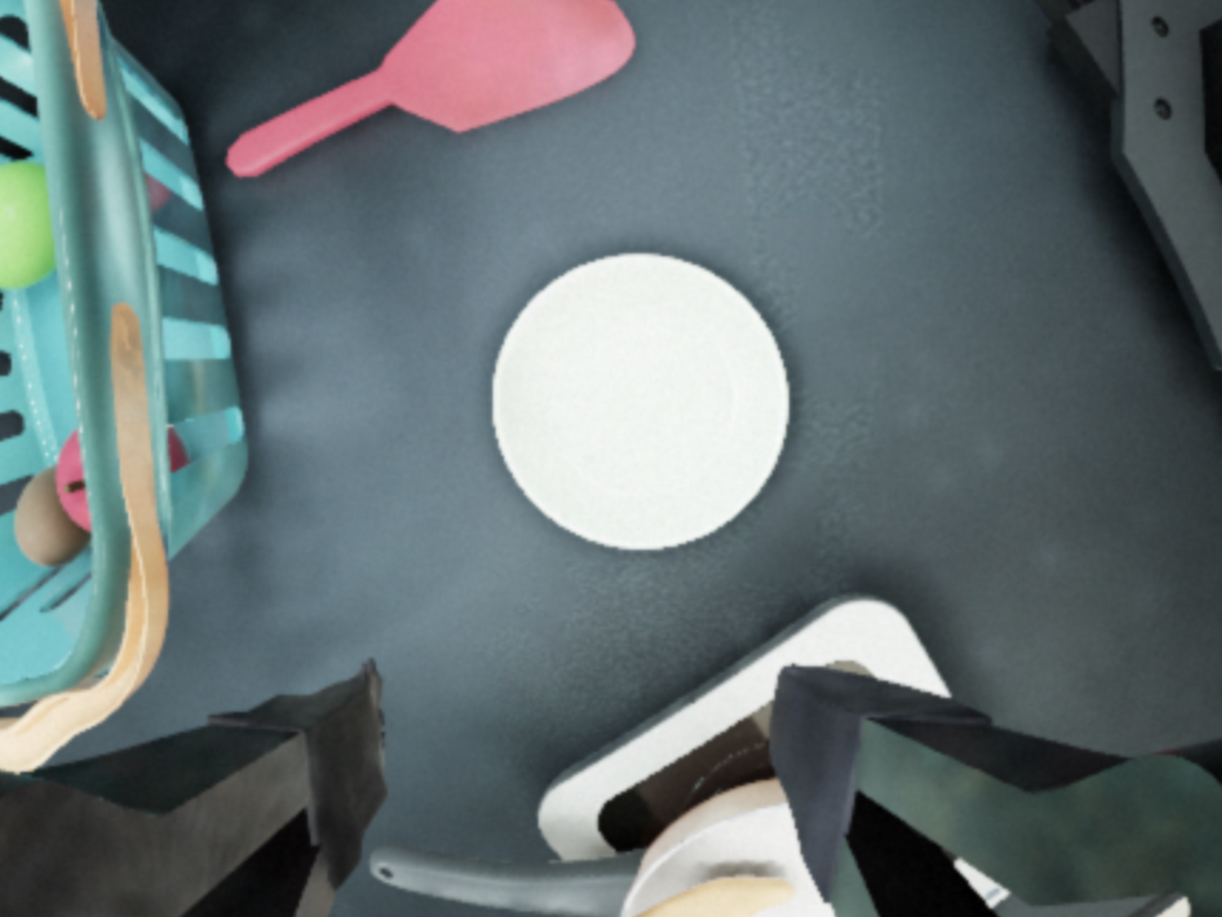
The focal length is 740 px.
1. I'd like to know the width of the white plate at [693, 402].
9.8 cm
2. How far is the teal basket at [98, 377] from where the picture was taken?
14.4 cm
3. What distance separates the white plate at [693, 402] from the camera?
24.4 cm
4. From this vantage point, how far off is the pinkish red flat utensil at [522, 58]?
22.3 cm
